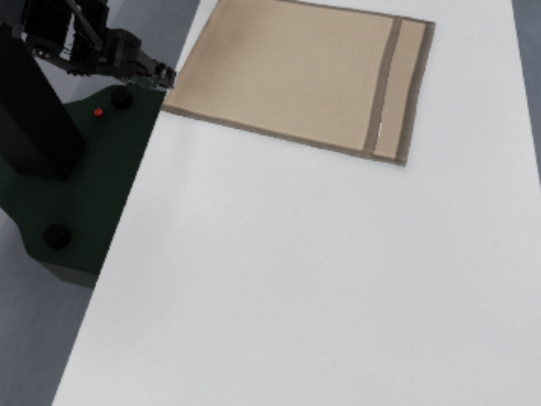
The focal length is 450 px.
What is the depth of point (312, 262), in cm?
62.5
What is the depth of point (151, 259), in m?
0.656
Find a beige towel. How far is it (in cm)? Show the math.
Position in the image: (239, 76)
Endpoints: (193, 46), (417, 94)
Size in the image = sqrt((417 - 193)**2 + (94 - 46)**2) = 229 px
True size ~ 40.9 cm
Distance from the camera = focal length * true size / size in the image = 450 * 40.9 / 229 = 80.4 cm
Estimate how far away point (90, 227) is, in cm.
120.9
